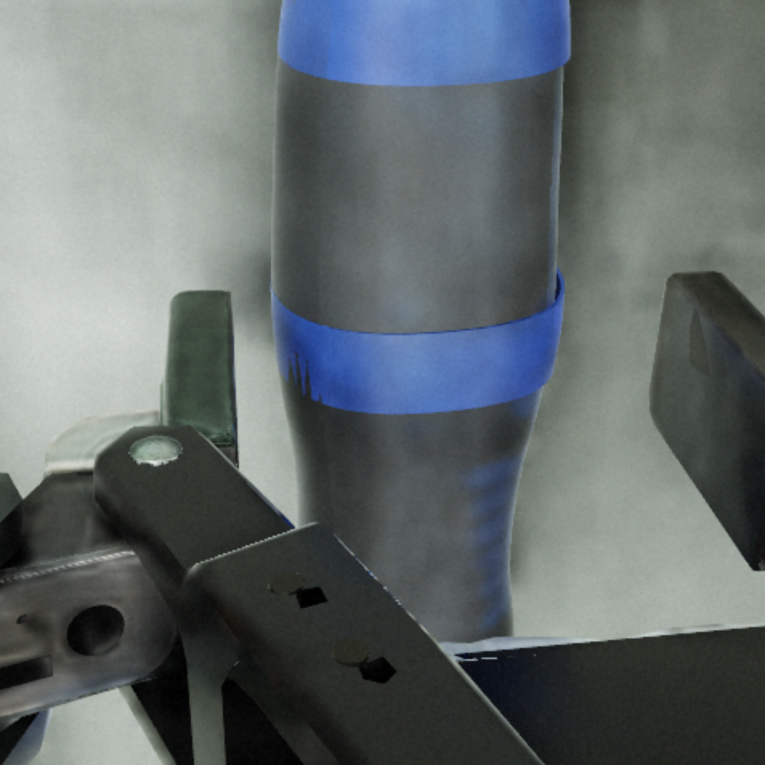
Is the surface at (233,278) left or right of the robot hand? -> Easy: left.
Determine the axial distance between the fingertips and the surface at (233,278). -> Estimated 1.5 centimeters.
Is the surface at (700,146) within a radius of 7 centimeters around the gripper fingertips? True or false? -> True
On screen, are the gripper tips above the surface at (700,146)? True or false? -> False.
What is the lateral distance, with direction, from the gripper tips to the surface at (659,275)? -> 3.5 centimeters to the right to line up with the surface at (659,275).
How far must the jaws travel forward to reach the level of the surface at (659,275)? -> Roughly 1.5 centimeters.
